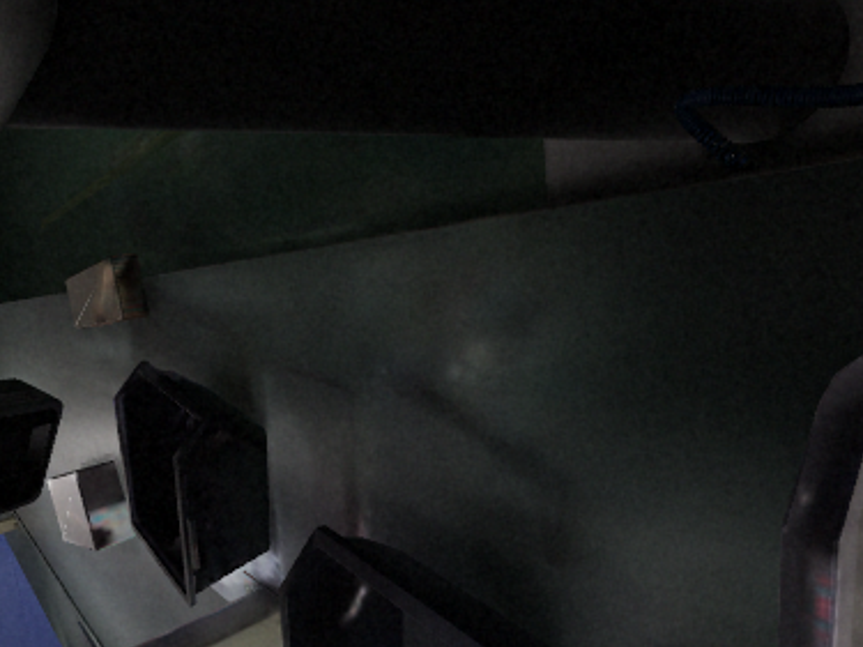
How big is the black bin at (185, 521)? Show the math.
Real span ≈ 15.6 cm
Edge pixels: (184, 377), (212, 584)
Apparent span = √((212 − 184)² + (584 − 377)²) = 209 px
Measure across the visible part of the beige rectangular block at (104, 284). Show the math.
Real span ≈ 6.2 cm
Edge pixels: (99, 260), (112, 321)
Apparent span = √((112 − 99)² + (321 − 260)²) = 62 px
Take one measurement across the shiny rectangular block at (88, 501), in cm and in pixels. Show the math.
Real span ≈ 11.0 cm
Edge pixels: (80, 469), (102, 549)
Apparent span = √((102 − 80)² + (549 − 469)²) = 83 px
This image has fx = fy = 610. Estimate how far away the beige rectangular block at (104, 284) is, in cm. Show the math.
Distance = focal length × real span / apparent span = 610 × 6.2 / 62 = 61.0 cm
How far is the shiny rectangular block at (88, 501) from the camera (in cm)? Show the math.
Distance = focal length × real span / apparent span = 610 × 11.0 / 83 = 80.8 cm
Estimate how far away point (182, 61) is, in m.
0.200
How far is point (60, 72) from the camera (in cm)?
18.6
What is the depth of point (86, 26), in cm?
17.7
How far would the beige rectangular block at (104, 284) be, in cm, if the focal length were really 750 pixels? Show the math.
Distance = focal length × real span / apparent span = 750 × 6.2 / 62 = 75.0 cm
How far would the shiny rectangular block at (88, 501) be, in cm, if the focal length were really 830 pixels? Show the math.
Distance = focal length × real span / apparent span = 830 × 11.0 / 83 = 110.0 cm
